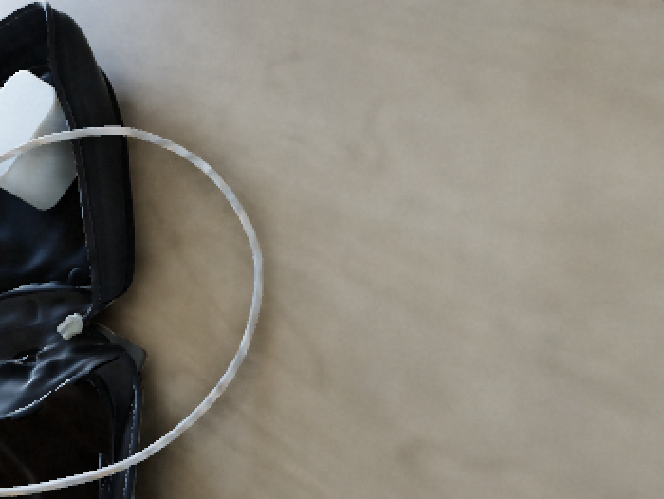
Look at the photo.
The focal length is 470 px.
viewer distance to the spot at (152,401): 6.5 inches
the spot at (342,236) observed depth: 6.4 inches
farther from viewpoint the spot at (116,21) vs the spot at (461,90): The spot at (116,21)
depth at the spot at (207,367): 6.4 inches
the spot at (209,277) camera depth: 6.8 inches
depth to the spot at (526,19): 6.5 inches
